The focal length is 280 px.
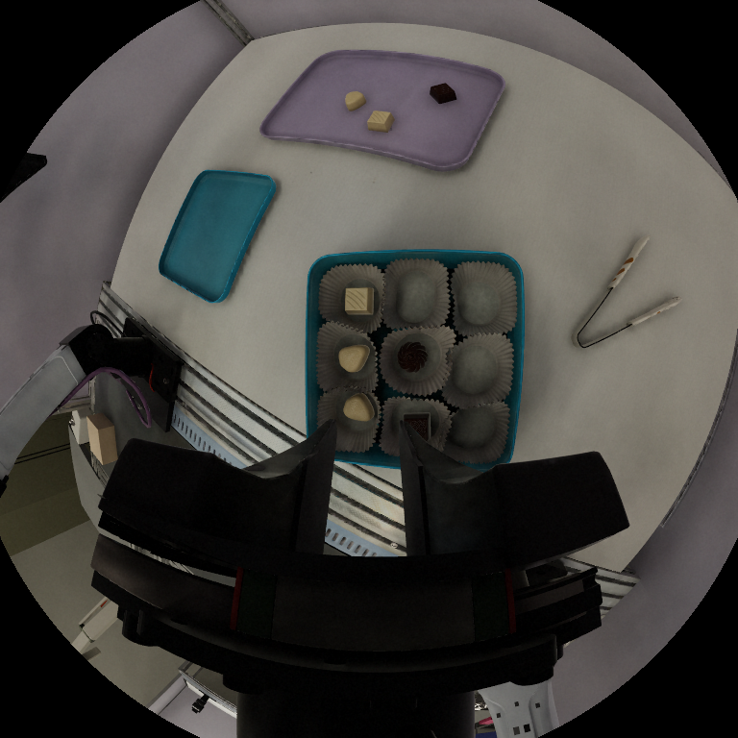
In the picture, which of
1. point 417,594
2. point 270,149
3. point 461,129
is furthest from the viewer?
point 270,149

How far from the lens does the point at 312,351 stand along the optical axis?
252 millimetres

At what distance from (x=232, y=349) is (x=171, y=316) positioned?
5.83 inches

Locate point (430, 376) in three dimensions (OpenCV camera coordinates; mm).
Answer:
(60, 7, 265)

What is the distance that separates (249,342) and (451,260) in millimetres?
245

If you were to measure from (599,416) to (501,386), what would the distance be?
0.133m

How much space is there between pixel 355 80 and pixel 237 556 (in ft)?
1.628

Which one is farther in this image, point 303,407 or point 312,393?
point 303,407

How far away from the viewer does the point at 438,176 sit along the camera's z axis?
0.248 meters

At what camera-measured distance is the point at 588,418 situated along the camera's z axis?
0.230m

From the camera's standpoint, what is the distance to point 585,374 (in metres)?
0.229

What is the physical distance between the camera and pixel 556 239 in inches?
8.81

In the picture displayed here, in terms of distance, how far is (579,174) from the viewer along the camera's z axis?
20.3 centimetres

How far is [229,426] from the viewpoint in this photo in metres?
0.337

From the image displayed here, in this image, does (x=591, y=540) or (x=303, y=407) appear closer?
(x=591, y=540)

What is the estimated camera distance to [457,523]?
43 millimetres

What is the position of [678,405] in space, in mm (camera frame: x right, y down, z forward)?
(388, 45, 191)
